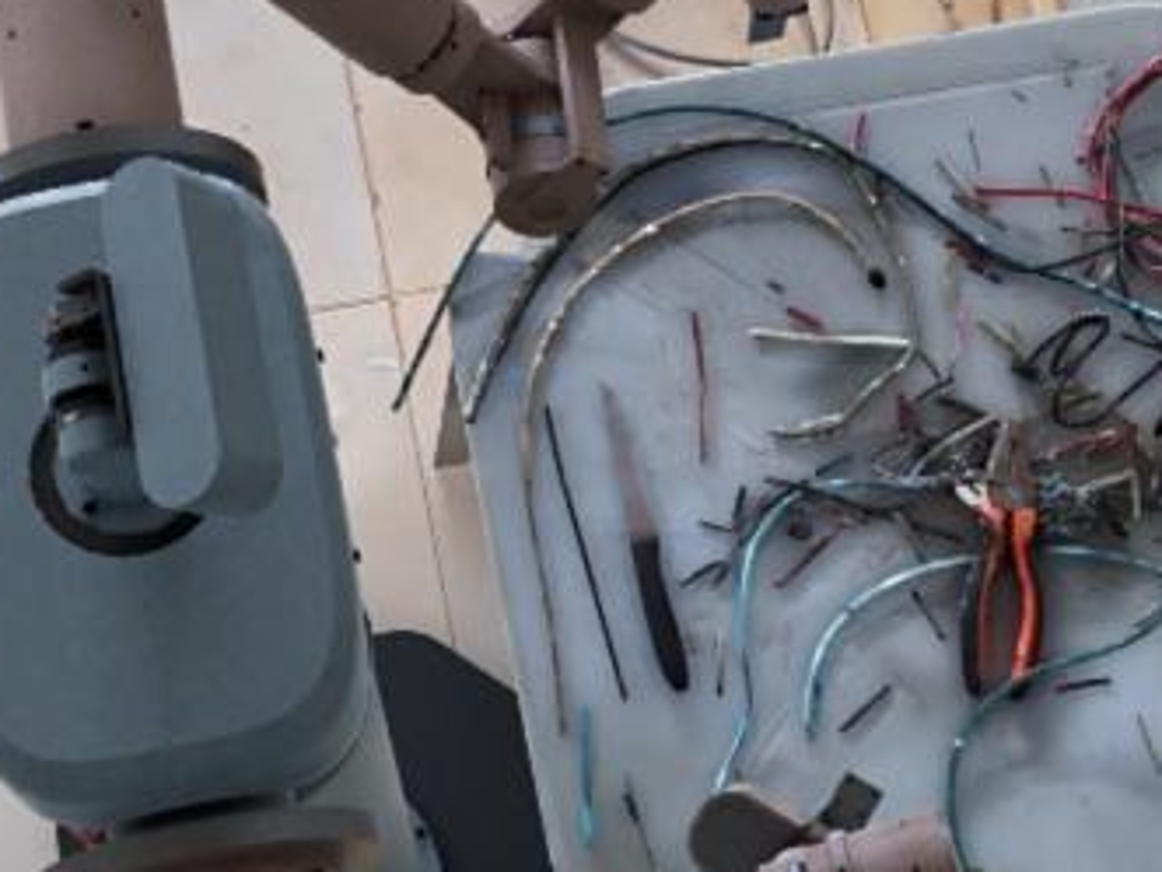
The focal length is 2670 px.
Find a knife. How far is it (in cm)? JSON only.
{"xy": [652, 583], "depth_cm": 180.4}
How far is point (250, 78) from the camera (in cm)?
270.6
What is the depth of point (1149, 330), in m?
1.880
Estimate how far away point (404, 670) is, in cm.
244.4
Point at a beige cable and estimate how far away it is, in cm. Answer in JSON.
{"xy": [876, 274], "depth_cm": 189.5}
